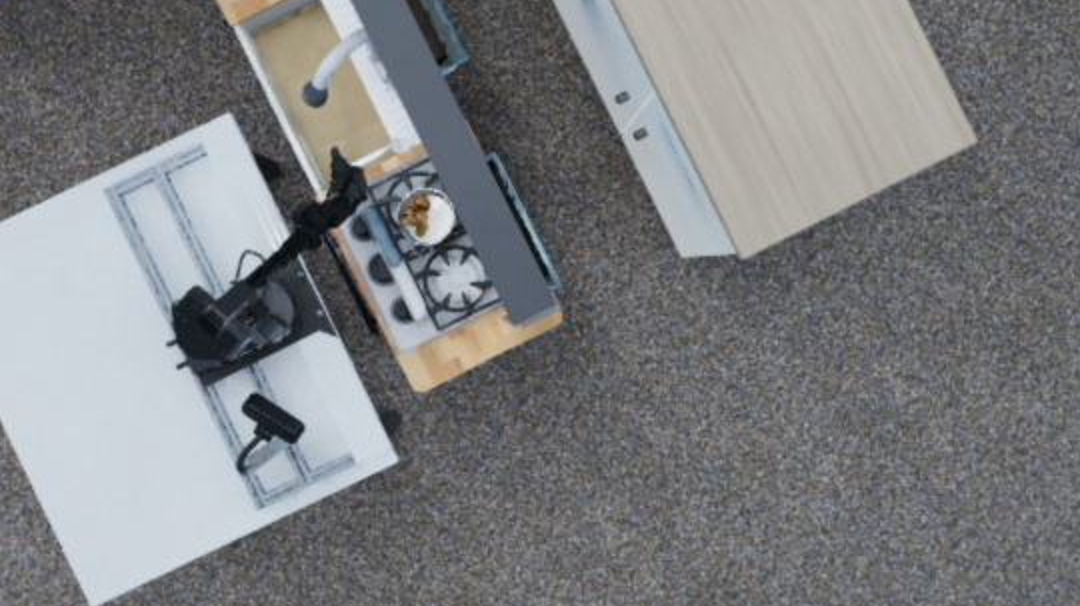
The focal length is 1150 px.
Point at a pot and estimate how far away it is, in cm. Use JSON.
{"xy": [441, 211], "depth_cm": 192.9}
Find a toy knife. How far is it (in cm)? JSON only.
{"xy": [407, 293], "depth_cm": 192.8}
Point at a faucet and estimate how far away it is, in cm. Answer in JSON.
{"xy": [315, 99], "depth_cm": 179.0}
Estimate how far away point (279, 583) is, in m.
2.50
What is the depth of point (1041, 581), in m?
2.49
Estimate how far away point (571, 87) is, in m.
2.49
